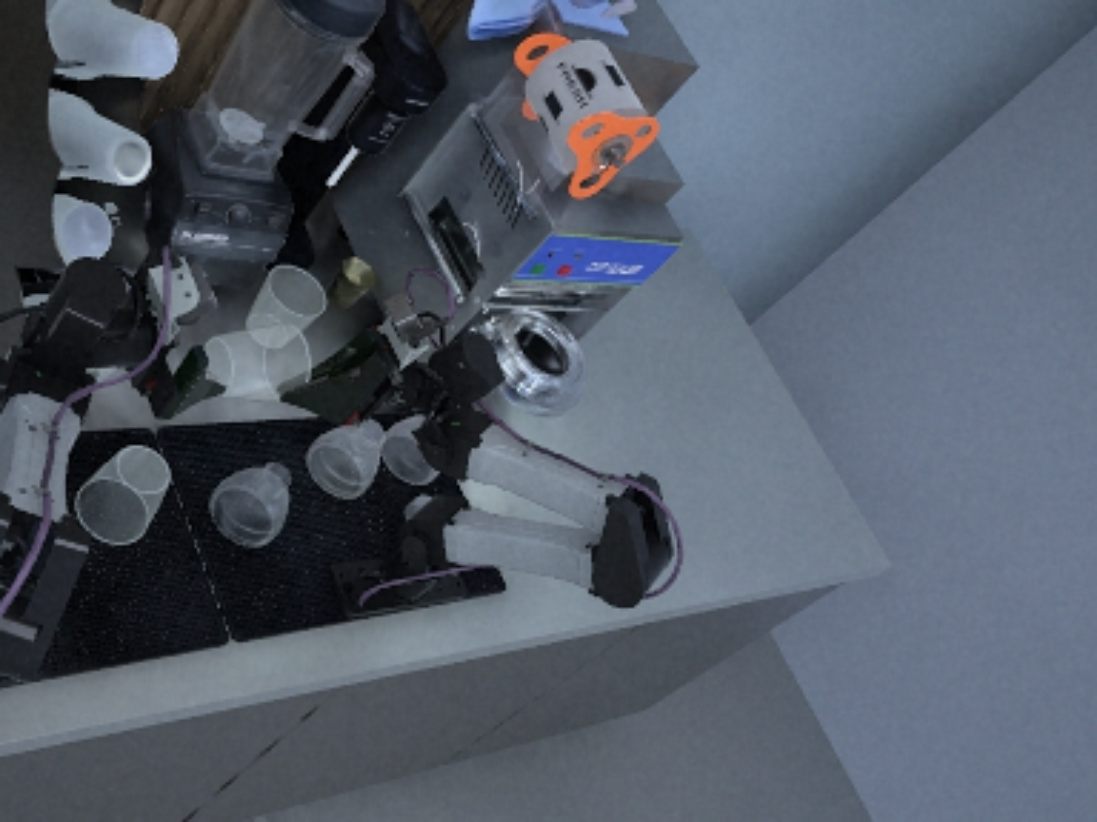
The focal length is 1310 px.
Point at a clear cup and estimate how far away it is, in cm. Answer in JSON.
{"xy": [269, 358], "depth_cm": 140.5}
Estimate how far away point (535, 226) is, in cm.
171.4
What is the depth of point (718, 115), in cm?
248.8
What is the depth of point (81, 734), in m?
1.38
